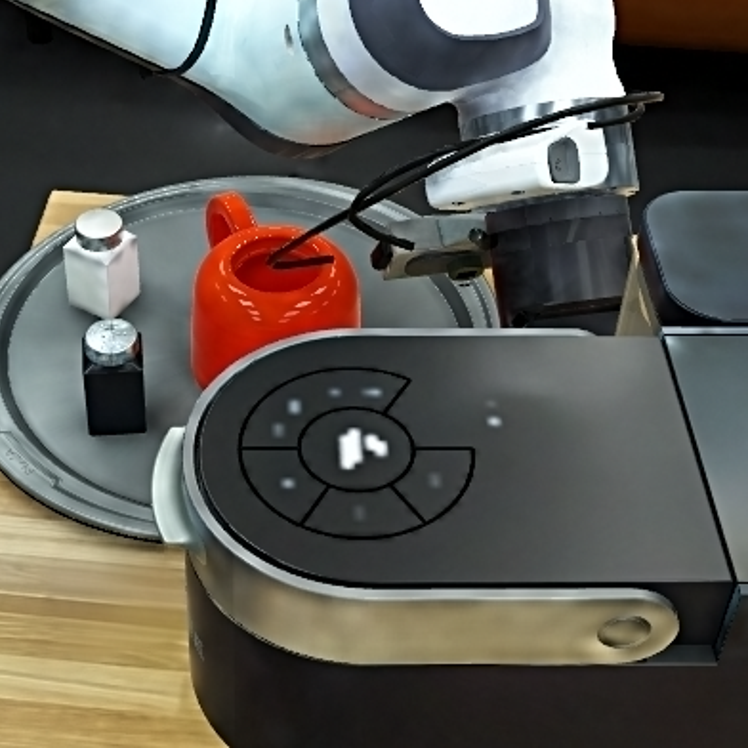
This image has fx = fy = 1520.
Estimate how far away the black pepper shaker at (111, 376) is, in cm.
89.1
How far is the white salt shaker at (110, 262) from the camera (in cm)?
97.1
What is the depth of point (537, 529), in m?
0.468
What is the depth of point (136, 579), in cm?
83.8
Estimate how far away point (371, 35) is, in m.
0.705
